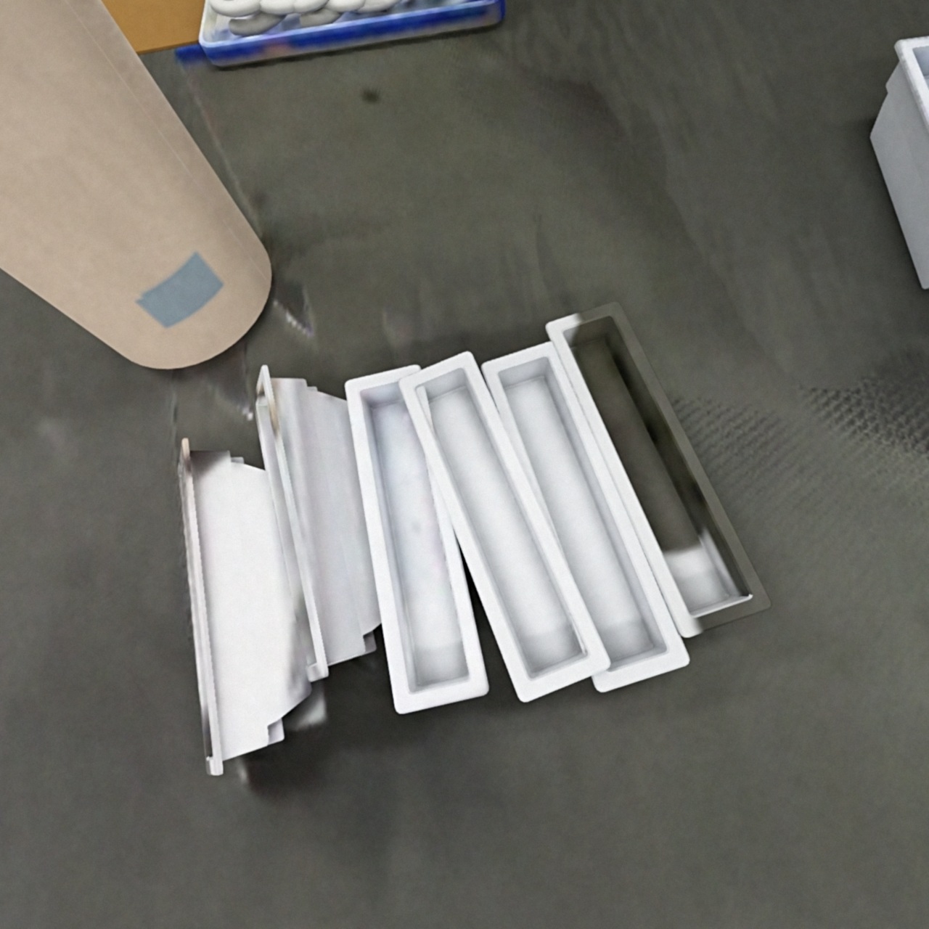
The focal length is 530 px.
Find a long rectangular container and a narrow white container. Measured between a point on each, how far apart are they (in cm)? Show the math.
Long rectangular container: pixel (589, 355), depth ~ 24.1 cm
Narrow white container: pixel (226, 581), depth ~ 22.1 cm
Difference across the image ~ 18.5 cm
Depth difference = 24.1 - 22.1 = 2.0 cm
Total distance = sqrt(difference across the image**2 + depth difference**2) = sqrt(18.5**2 + 2.0**2) = 18.6 cm
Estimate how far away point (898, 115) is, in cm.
26.7
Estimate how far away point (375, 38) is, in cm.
35.4
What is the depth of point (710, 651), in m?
0.218
